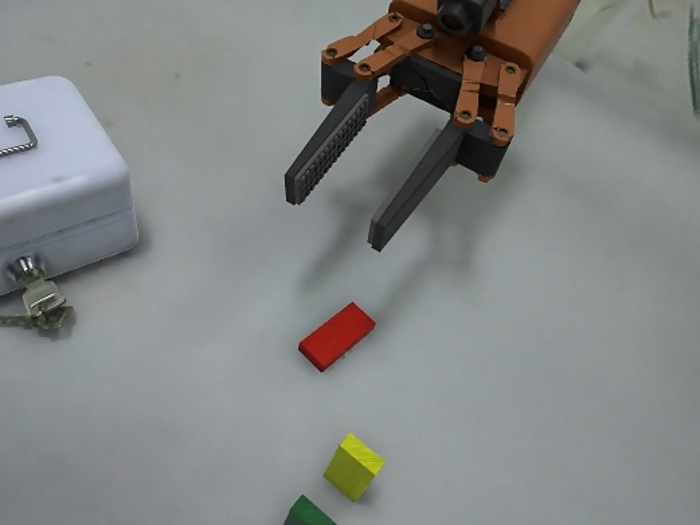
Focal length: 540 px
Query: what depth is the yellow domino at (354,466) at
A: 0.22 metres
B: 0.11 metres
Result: A
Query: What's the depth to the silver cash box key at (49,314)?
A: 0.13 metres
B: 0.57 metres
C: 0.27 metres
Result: C
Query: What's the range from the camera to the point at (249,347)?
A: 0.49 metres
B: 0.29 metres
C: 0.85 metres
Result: B
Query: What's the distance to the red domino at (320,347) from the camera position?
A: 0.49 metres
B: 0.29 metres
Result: B
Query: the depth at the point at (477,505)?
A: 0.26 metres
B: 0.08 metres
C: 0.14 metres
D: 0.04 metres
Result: A
